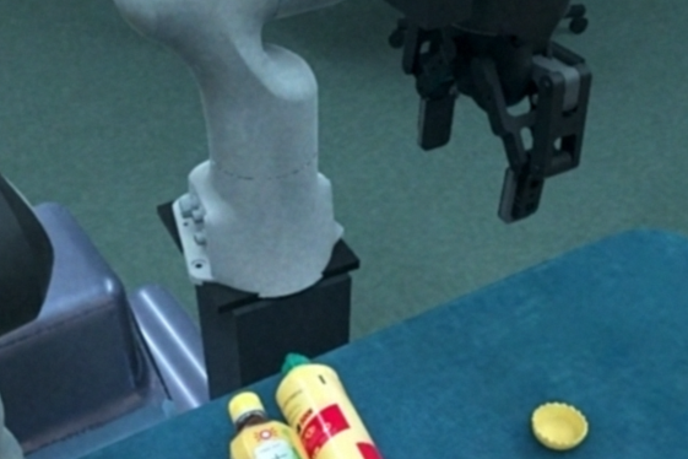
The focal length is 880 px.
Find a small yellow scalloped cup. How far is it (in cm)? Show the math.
Location: (559, 422)
Opposite edges: (532, 425), (587, 425)
Size in the image = 587 − 532 = 55 px
Physical size ≈ 4.8 cm
Depth = focal length × physical size / size in the image = 880 × 4.8 / 55 = 76.8 cm
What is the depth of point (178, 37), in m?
0.736
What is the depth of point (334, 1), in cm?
77.8
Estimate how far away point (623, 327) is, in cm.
88.9
